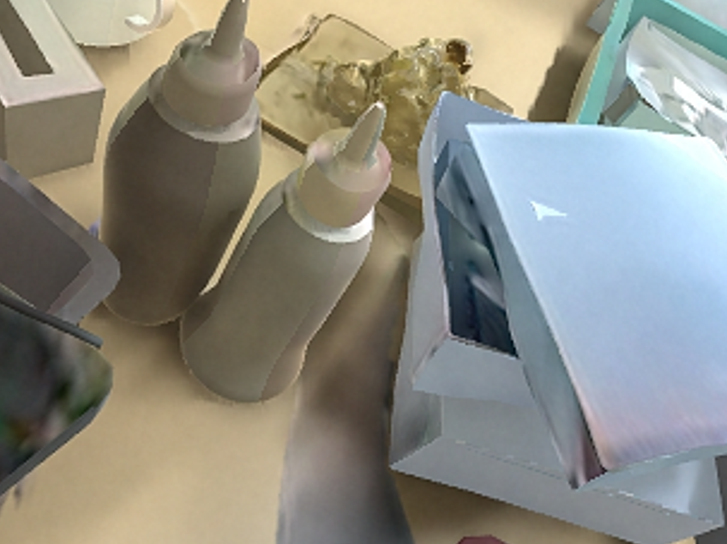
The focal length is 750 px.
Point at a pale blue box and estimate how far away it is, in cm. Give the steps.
Position in the image: (723, 336)
Opposite edges: (572, 124), (724, 454)
Apparent size = sqrt((724 - 572)**2 + (454 - 124)**2) = 363 px
Physical size ~ 13.1 cm
Depth = focal length * physical size / apparent size = 750 * 13.1 / 363 = 27.1 cm
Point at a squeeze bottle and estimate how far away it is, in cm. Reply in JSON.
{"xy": [277, 267], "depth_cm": 24.4}
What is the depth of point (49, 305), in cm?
27.0
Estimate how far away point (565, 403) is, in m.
0.237
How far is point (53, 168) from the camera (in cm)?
33.8
